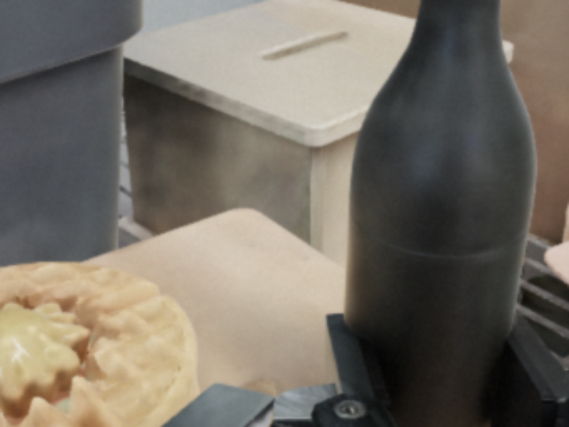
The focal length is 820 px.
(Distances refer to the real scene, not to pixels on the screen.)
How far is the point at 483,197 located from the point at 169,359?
0.229 ft

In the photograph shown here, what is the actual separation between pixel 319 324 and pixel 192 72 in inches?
7.64

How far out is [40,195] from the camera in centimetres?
29.5

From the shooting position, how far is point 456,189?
131 millimetres

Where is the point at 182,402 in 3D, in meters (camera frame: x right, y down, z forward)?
(-0.019, 0.035, 0.155)

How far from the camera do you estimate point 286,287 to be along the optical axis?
22.3 cm

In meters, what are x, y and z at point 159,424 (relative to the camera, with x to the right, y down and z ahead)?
(-0.022, 0.038, 0.148)

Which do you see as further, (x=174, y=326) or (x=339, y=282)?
(x=339, y=282)

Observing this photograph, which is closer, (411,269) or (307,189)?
(411,269)

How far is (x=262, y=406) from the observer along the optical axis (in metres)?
0.118

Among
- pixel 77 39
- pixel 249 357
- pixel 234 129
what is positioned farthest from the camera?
pixel 234 129

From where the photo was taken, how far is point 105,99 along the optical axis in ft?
0.974

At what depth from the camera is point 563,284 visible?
1.025 metres

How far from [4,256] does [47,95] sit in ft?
0.203

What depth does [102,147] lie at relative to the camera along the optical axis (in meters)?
0.306

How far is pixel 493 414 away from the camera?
16.2cm
